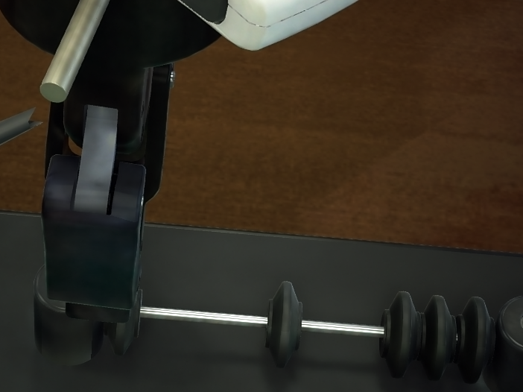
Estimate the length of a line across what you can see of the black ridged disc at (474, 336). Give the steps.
Physical size ≈ 3.1 cm
Edges: (472, 383), (477, 296)
Size in pixels = sqrt((477 - 472)^2 + (383 - 296)^2) = 87 px
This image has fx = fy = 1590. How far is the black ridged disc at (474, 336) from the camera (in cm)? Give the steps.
Depth = focal length * physical size / size in pixels = 1590 * 3.1 / 87 = 56.7 cm
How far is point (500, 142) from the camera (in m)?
1.826
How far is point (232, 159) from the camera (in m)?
1.792
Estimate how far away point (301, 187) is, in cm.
177.1
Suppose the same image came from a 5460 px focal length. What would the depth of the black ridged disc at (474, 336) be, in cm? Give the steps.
Depth = focal length * physical size / size in pixels = 5460 * 3.1 / 87 = 194.6 cm
